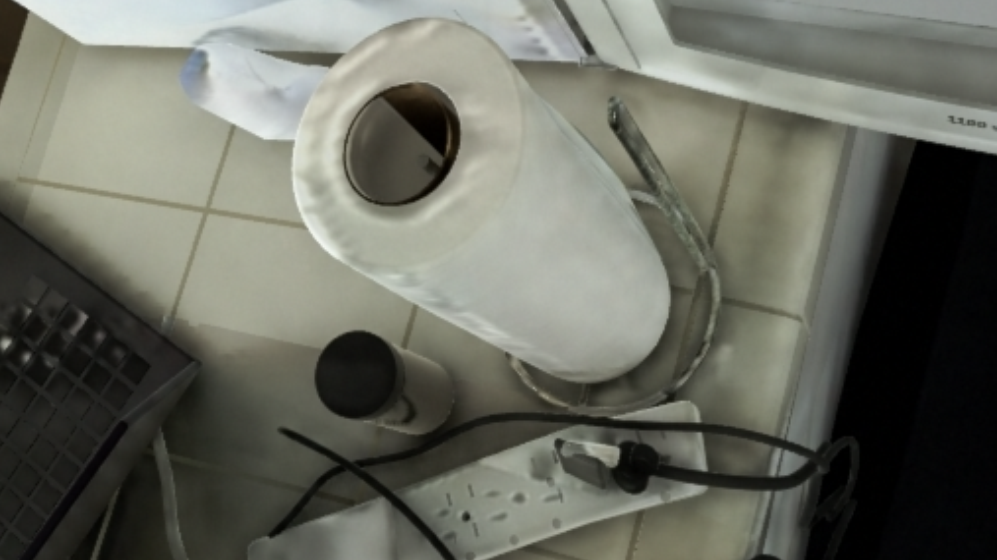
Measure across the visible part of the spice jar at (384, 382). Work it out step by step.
Physical size ≈ 4.1 cm
Opposite edges: (371, 423), (397, 345)
Size in pixels = √((397 - 371)² + (423 - 345)²) = 82 px
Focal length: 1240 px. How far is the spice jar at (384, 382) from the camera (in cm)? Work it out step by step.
Distance from the camera = focal length × physical size / size in pixels = 1240 × 4.1 / 82 = 62.0 cm
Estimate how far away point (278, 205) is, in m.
0.767
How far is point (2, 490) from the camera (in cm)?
76.6
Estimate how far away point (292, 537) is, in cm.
67.5
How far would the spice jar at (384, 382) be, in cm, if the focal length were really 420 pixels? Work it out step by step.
Distance from the camera = focal length × physical size / size in pixels = 420 × 4.1 / 82 = 21.0 cm
